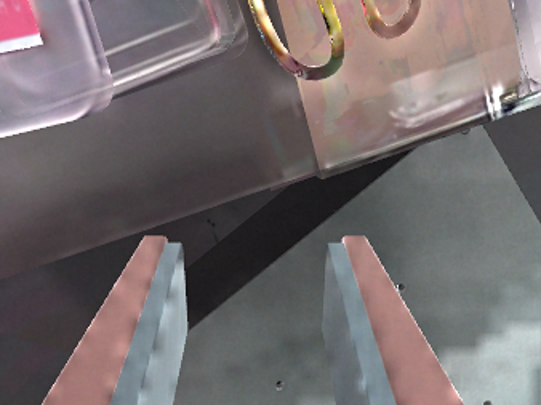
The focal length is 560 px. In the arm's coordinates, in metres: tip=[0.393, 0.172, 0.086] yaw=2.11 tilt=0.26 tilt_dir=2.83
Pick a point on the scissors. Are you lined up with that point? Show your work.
Scissors: at (336, 56)
Going straight down, the gripper lands at: (192, 174)
Error right in the image ~ 0.061 m
Error up in the image ~ 0.049 m
Image right, in the arm's axes = (cos(yaw), sin(yaw)) = (cos(2.11), sin(2.11)) = (-0.513, 0.858)
Image up, in the arm's axes = (-sin(yaw), cos(yaw)) = (-0.858, -0.513)
Move = error right * image right + error up * image up = 0.061 * (-0.513, 0.858) + 0.049 * (-0.858, -0.513) = (-0.073, 0.027) m
Target = tip + move = (0.393, 0.172) + (-0.073, 0.027) = (0.320, 0.199) m
Distance to move = sqrt((-0.073)**2 + 0.027**2) = 0.078 m
Lined up (within 0.02 m)? 0.078 >= 0.02, so no
